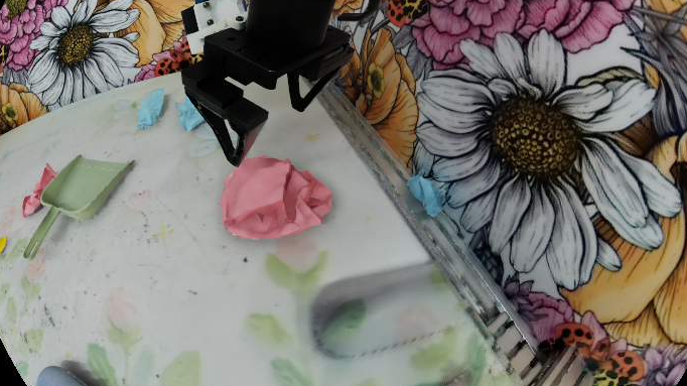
I'm wondering whether the large pink paper scrap at x=247, y=212 is less wide than 50 millimetres. (yes/no)
No.

When you look at this picture and think about how far things are from the camera, which would you say is nearer, the light blue paper scrap at x=422, y=186 or the large pink paper scrap at x=247, y=212?
large pink paper scrap

From where this photo was taken, how far away is the light green dustpan at x=96, y=182 (mm)?
236

